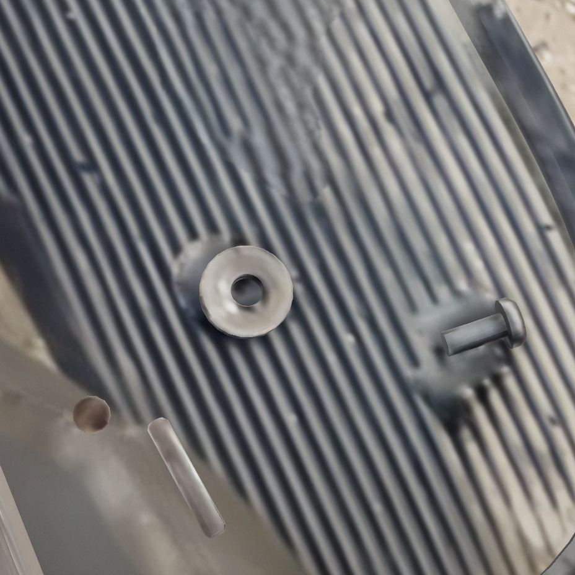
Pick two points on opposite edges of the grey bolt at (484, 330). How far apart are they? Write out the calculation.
Actual size ≈ 1.9 cm
Opposite edges: (443, 345), (522, 318)
Size in pixels = √((522 − 443)² + (345 − 318)²) = 83 px
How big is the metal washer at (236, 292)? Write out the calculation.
Actual size ≈ 2.1 cm
Opposite edges: (199, 292), (293, 292)
Size in pixels = 293 − 199 = 94 px
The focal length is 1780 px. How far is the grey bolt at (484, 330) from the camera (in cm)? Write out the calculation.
Distance from the camera = focal length × actual size / size in pixels = 1780 × 1.9 / 83 = 40.7 cm
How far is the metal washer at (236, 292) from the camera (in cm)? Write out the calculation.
Distance from the camera = focal length × actual size / size in pixels = 1780 × 2.1 / 94 = 39.8 cm
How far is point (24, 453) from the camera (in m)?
0.401
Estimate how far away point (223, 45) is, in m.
0.432
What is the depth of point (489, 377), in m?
0.413
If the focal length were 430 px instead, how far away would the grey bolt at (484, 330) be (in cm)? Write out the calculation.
Distance from the camera = focal length × actual size / size in pixels = 430 × 1.9 / 83 = 9.8 cm
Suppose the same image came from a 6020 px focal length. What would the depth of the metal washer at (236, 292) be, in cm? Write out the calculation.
Distance from the camera = focal length × actual size / size in pixels = 6020 × 2.1 / 94 = 134.5 cm
